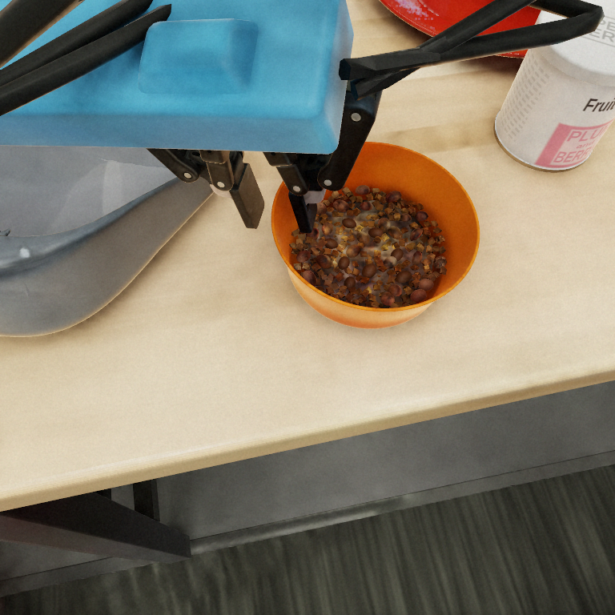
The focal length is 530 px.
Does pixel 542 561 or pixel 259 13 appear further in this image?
pixel 542 561

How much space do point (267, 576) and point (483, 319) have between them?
1027 millimetres

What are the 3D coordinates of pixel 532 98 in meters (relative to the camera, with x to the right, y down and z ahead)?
(0.150, -0.139, 0.355)

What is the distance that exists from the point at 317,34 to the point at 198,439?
0.228m

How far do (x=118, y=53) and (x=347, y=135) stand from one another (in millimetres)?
131

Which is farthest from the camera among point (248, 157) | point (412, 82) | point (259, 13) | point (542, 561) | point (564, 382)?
point (542, 561)

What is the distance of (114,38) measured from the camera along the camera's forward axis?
0.127 metres

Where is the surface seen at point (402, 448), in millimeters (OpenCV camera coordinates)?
(232, 343, 1304)

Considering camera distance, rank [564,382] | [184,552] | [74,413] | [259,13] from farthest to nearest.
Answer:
[184,552]
[564,382]
[74,413]
[259,13]

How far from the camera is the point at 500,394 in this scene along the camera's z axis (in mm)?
320

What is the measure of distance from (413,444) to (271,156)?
3.808 ft

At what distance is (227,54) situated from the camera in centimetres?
12.2

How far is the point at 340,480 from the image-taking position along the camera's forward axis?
1.262 metres

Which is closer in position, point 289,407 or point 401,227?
point 289,407

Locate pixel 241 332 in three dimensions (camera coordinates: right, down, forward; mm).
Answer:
(-40, 15, 325)

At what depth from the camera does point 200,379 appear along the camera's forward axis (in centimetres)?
31.1

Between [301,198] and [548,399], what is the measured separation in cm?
128.8

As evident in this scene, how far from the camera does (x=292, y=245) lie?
33.5 centimetres

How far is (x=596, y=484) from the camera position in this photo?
1288 mm

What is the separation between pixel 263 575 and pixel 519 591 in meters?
0.564

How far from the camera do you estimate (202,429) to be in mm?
297

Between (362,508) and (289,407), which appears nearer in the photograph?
(289,407)

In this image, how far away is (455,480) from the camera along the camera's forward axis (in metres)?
1.274
